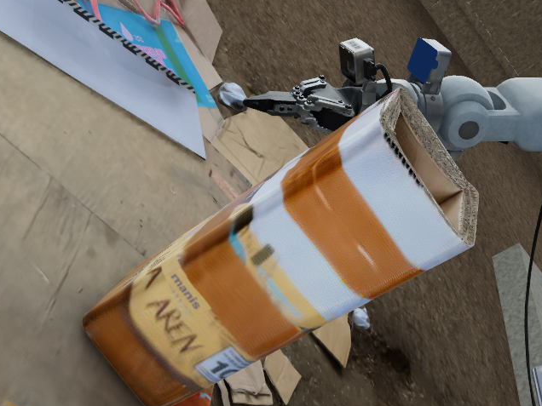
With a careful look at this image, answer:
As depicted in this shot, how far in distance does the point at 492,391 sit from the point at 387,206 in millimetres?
1897

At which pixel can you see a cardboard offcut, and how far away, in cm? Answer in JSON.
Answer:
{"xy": [263, 394], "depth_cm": 117.4}

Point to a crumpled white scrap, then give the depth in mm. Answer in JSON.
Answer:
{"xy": [233, 101], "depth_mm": 1697}

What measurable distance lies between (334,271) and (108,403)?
0.203 meters

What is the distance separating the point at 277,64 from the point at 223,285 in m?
1.687

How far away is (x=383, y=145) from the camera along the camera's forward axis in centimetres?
42.9

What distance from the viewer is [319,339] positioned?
1439 mm

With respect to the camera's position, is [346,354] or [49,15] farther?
[346,354]

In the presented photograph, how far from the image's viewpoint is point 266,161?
1.656 meters

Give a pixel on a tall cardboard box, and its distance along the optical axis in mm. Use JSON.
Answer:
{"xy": [250, 269], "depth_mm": 486}

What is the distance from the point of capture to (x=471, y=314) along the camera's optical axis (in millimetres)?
2366

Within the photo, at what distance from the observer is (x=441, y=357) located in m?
1.956

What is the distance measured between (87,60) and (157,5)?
0.935m

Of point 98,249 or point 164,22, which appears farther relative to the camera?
point 164,22

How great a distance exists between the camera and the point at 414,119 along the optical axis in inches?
20.28

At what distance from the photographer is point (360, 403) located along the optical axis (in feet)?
4.862

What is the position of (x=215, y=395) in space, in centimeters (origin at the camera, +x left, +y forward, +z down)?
(8.5, 109.3, 29.5)

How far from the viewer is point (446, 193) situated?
1.705 ft

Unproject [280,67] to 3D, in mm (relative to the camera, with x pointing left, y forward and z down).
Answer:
(-29, 2122, -405)

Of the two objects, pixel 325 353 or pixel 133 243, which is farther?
pixel 325 353
